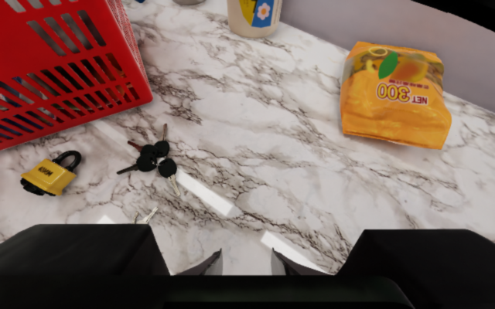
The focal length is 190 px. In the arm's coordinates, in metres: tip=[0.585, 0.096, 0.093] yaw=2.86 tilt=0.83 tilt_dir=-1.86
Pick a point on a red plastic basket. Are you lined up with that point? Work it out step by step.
Red plastic basket: at (25, 45)
Going straight down, the gripper lands at: (248, 244)
Offset right in the image ≈ -0.233 m
Offset up in the image ≈ 0.190 m
Image right, in the arm's axes = (cos(yaw), sin(yaw)) = (cos(2.86), sin(2.86)) = (-0.961, 0.278)
Image up, in the arm's axes = (-sin(yaw), cos(yaw)) = (-0.278, -0.961)
Move = offset right · image right + offset up · image up = -0.233 · (-0.961, 0.278) + 0.190 · (-0.278, -0.961) = (0.171, -0.247) m
Target = tip + move = (0.585, 0.096) + (0.171, -0.247) = (0.756, -0.151) m
Distance to move = √(0.171² + (-0.247)²) = 0.300 m
Lined up (within 0.02 m)? 0.300 ≥ 0.02, so no
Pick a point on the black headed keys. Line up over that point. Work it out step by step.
Black headed keys: at (165, 168)
Going straight down, the gripper lands at: (248, 244)
Offset right in the image ≈ -0.125 m
Offset up in the image ≈ 0.103 m
Image right, in the arm's axes = (cos(yaw), sin(yaw)) = (cos(2.86), sin(2.86)) = (-0.961, 0.278)
Image up, in the arm's axes = (-sin(yaw), cos(yaw)) = (-0.278, -0.961)
Move = offset right · image right + offset up · image up = -0.125 · (-0.961, 0.278) + 0.103 · (-0.278, -0.961) = (0.091, -0.134) m
Target = tip + move = (0.585, 0.096) + (0.091, -0.134) = (0.676, -0.038) m
Distance to move = √(0.091² + (-0.134)²) = 0.162 m
Lined up to begin with (within 0.02 m)? 0.162 ≥ 0.02, so no
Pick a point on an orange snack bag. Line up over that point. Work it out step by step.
Orange snack bag: at (380, 90)
Going straight down, the gripper lands at: (248, 244)
Offset right in the image ≈ 0.201 m
Offset up in the image ≈ 0.211 m
Image right, in the arm's axes = (cos(yaw), sin(yaw)) = (cos(2.86), sin(2.86)) = (-0.961, 0.278)
Image up, in the arm's axes = (-sin(yaw), cos(yaw)) = (-0.278, -0.961)
Move = offset right · image right + offset up · image up = 0.201 · (-0.961, 0.278) + 0.211 · (-0.278, -0.961) = (-0.252, -0.147) m
Target = tip + move = (0.585, 0.096) + (-0.252, -0.147) = (0.333, -0.051) m
Distance to move = √((-0.252)² + (-0.147)²) = 0.292 m
Lined up to begin with (within 0.02 m)? 0.292 ≥ 0.02, so no
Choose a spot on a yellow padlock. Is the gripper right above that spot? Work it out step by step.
Yellow padlock: at (56, 174)
Going straight down, the gripper lands at: (248, 244)
Offset right in the image ≈ -0.264 m
Offset up in the image ≈ 0.087 m
Image right, in the arm's axes = (cos(yaw), sin(yaw)) = (cos(2.86), sin(2.86)) = (-0.961, 0.278)
Image up, in the arm's axes = (-sin(yaw), cos(yaw)) = (-0.278, -0.961)
Move = offset right · image right + offset up · image up = -0.264 · (-0.961, 0.278) + 0.087 · (-0.278, -0.961) = (0.230, -0.157) m
Target = tip + move = (0.585, 0.096) + (0.230, -0.157) = (0.815, -0.061) m
Distance to move = √(0.230² + (-0.157)²) = 0.278 m
Lined up (within 0.02 m)? 0.278 ≥ 0.02, so no
